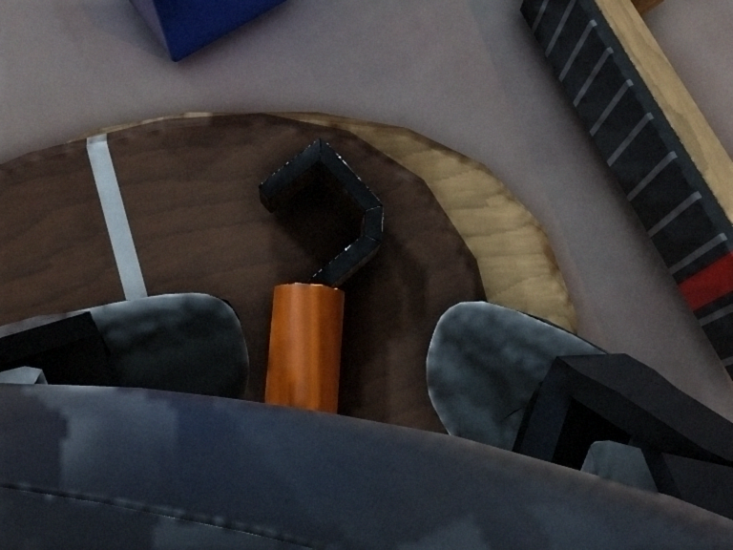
Question: how far is it the spot at 463,253 to the spot at 583,54
Measure in cm. A rough figure will do. Leave out the unit.
Answer: 5

Question: how far away is the spot at 366,137 from the camera in this shot
Measure in cm. A rough figure will do. Leave out the unit.
Answer: 15

Question: What's the distance to the spot at 570,43 from the camera position in cm? A rough figure will do. Leave out the unit.
Answer: 15

